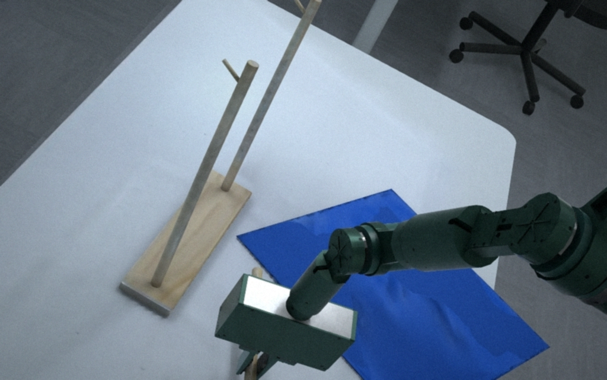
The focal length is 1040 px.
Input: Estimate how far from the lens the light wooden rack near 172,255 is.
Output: 1.40 m.
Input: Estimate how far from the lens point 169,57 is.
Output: 1.92 m.
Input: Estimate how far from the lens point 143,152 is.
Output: 1.67 m.
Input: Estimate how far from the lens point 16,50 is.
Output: 3.05 m.
